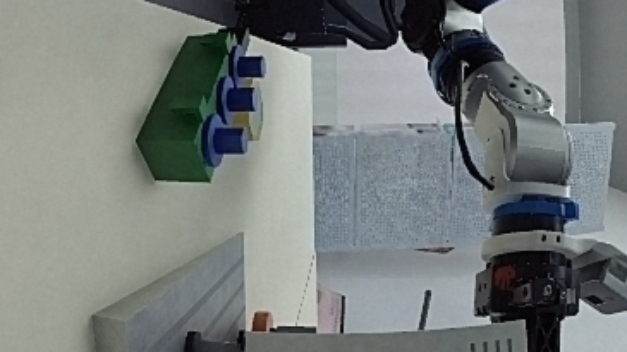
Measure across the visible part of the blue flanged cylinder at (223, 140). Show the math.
Physical size ≈ 1.9 cm
Edge pixels: (200, 140), (247, 140)
Size in the image = 247 − 200 = 47 px
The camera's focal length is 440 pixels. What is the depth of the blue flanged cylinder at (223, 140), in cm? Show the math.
Distance from the camera = focal length × physical size / size in the image = 440 × 1.9 / 47 = 17.8 cm
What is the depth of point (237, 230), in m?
0.321
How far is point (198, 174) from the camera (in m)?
0.179
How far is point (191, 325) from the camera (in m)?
0.189
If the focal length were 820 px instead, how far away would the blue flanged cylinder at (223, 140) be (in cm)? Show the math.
Distance from the camera = focal length × physical size / size in the image = 820 × 1.9 / 47 = 33.1 cm
